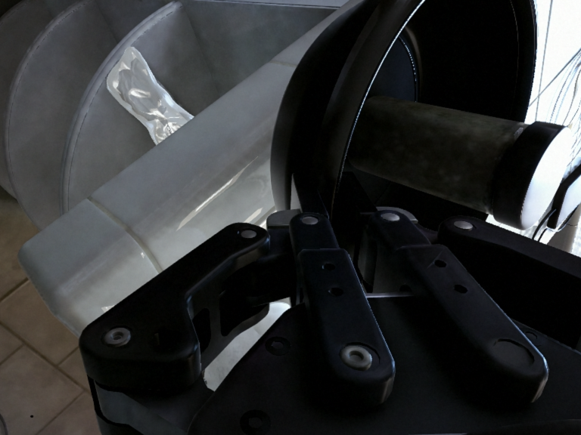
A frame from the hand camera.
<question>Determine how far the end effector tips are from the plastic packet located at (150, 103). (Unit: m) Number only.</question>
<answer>0.414</answer>
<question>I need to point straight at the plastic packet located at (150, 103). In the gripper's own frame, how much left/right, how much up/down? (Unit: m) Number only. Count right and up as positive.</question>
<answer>-0.134, -0.055</answer>
